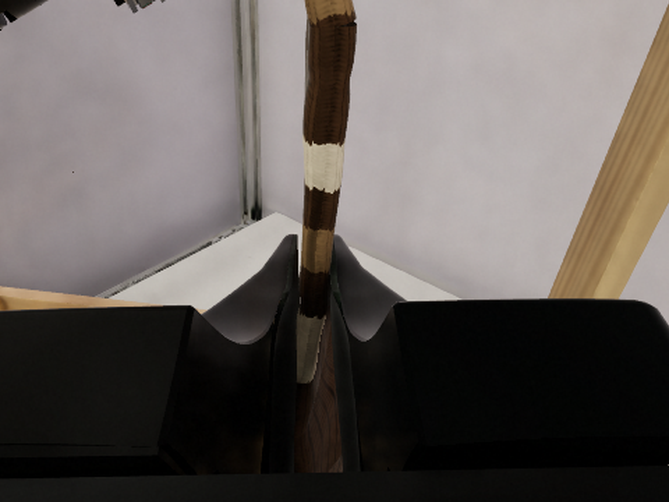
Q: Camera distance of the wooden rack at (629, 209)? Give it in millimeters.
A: 260 mm
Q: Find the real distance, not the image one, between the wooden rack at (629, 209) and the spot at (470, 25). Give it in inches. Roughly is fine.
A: 13 in
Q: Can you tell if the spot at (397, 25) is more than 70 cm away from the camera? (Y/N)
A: N
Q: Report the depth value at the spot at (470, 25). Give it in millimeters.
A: 515 mm
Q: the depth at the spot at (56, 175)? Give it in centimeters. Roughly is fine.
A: 55 cm
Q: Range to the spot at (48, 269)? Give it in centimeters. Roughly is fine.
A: 59 cm
